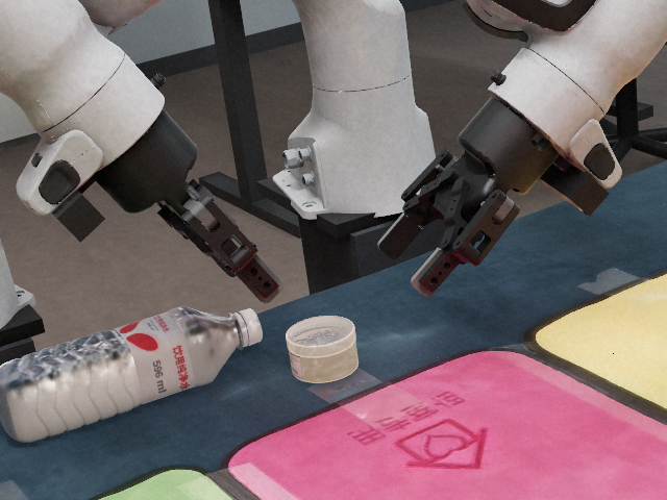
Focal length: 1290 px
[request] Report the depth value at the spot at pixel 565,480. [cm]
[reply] 90 centimeters.
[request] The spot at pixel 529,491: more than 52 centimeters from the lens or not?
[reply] Yes.
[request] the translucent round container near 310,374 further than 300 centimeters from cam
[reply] No.
